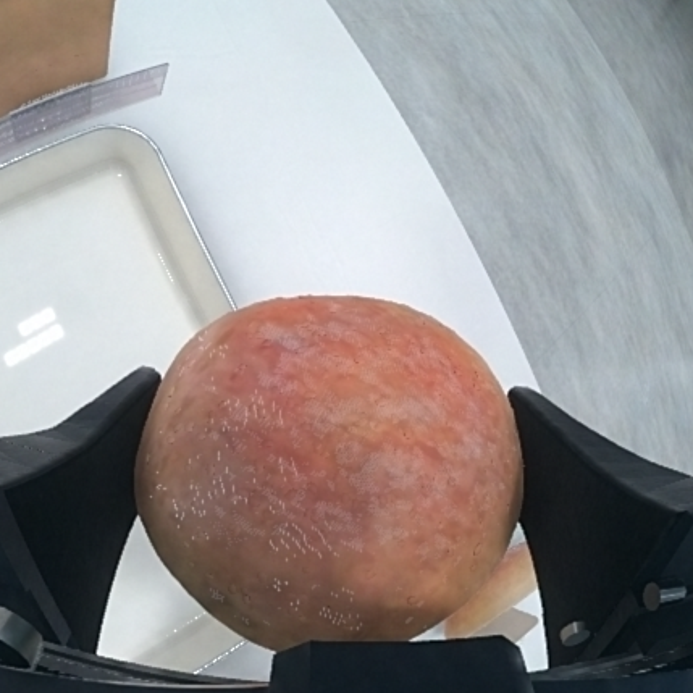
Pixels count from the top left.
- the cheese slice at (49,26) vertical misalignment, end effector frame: 12.9 cm up.
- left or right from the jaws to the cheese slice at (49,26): Left.
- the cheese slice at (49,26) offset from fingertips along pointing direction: 9.6 cm.
